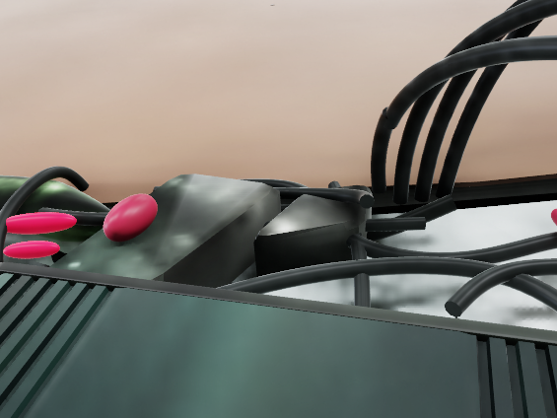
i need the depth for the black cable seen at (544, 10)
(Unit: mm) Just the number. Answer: 145
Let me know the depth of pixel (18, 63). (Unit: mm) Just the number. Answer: 388
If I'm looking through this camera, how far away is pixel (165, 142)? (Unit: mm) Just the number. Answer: 267
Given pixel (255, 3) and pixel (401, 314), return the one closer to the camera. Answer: pixel (401, 314)
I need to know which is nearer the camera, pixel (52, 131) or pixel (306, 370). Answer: pixel (306, 370)
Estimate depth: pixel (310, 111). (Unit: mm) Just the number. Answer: 286
